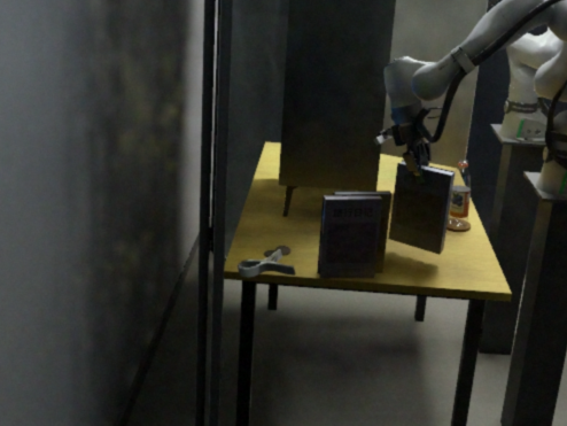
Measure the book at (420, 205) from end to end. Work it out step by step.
Real span ≈ 25.0 cm
Edge pixels: (414, 246), (426, 165)
Apparent span = sqrt((426 - 414)^2 + (246 - 165)^2) = 82 px
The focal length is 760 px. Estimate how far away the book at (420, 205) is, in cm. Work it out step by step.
Distance = focal length * real span / apparent span = 760 * 25.0 / 82 = 231.7 cm
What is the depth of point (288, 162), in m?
2.423
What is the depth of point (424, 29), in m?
2.599
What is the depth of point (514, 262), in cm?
306.5
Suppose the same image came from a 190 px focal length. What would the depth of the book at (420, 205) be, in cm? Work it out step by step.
Distance = focal length * real span / apparent span = 190 * 25.0 / 82 = 57.9 cm
